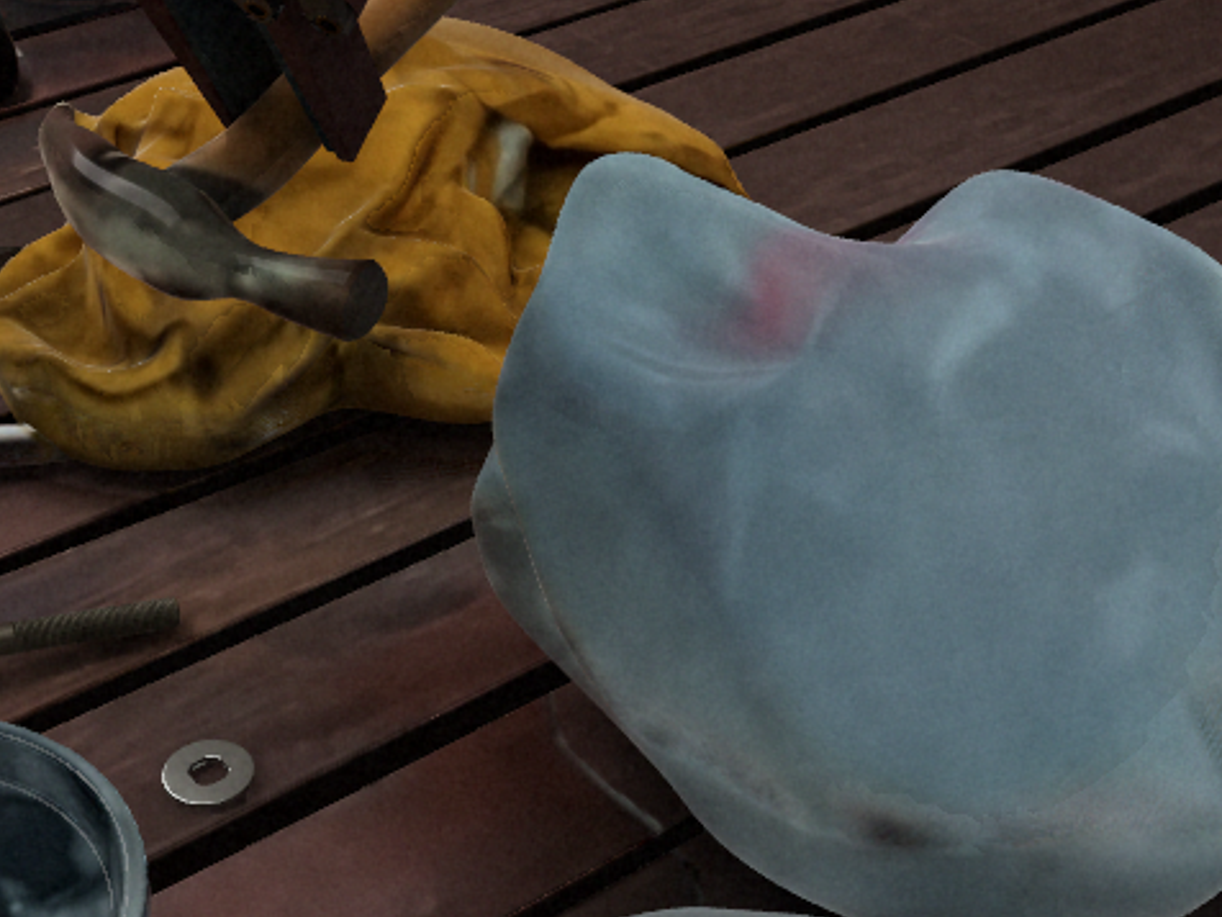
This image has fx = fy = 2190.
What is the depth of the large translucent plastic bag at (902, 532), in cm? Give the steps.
Physical size ≈ 16.9 cm
Opposite edges: (827, 909), (973, 177)
Size in the image = √((973 - 827)² + (909 - 177)²) = 746 px
Depth = focal length · physical size / size in the image = 2190 · 16.9 / 746 = 49.6 cm
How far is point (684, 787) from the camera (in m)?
0.48
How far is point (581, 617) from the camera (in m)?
0.49
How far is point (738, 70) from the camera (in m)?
0.97
